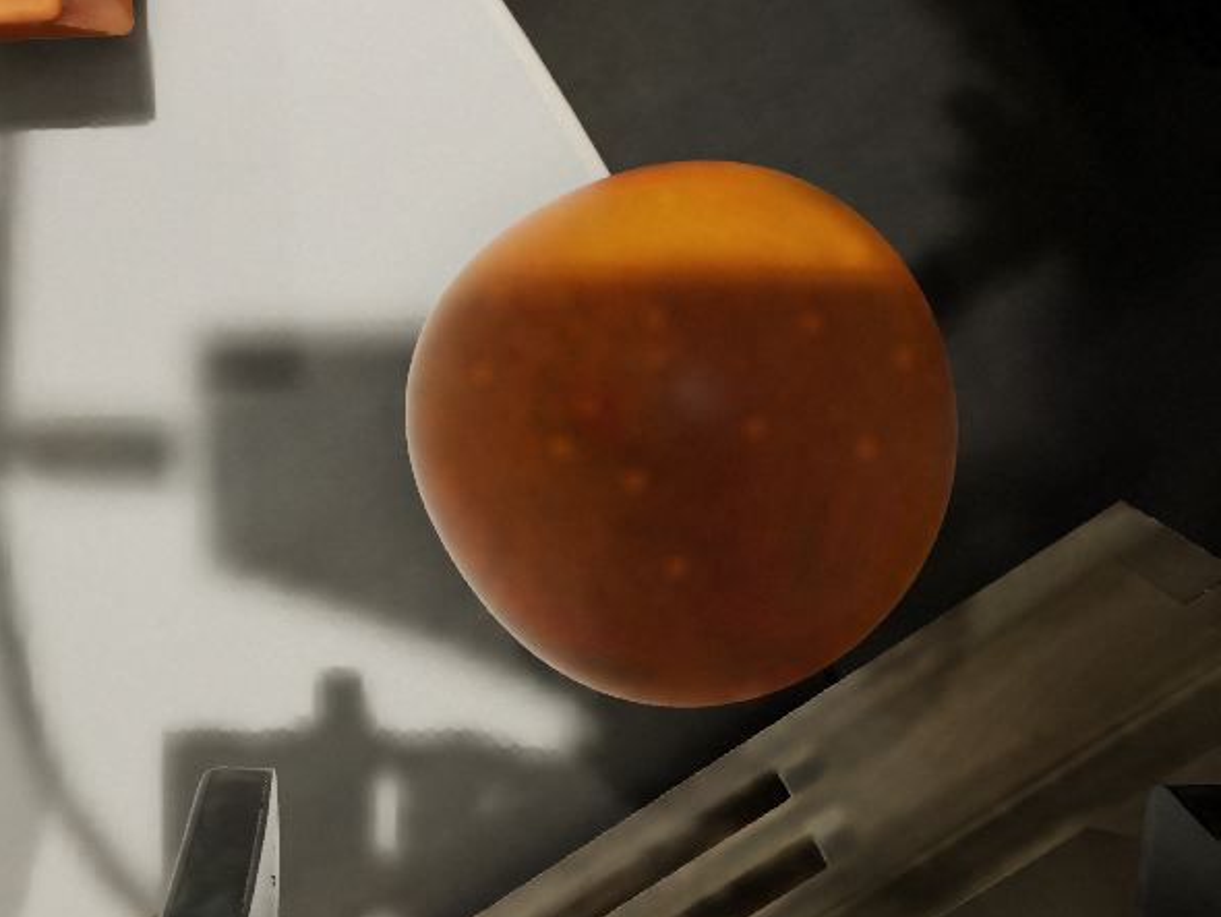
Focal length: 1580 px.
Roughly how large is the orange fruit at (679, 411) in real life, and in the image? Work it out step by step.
Real span ≈ 6.6 cm
Edges: (569, 191), (811, 675)
Apparent span = √((811 − 569)² + (675 − 191)²) = 541 px
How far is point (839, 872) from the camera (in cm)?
21.0
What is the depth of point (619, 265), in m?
0.179
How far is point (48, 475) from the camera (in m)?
0.248
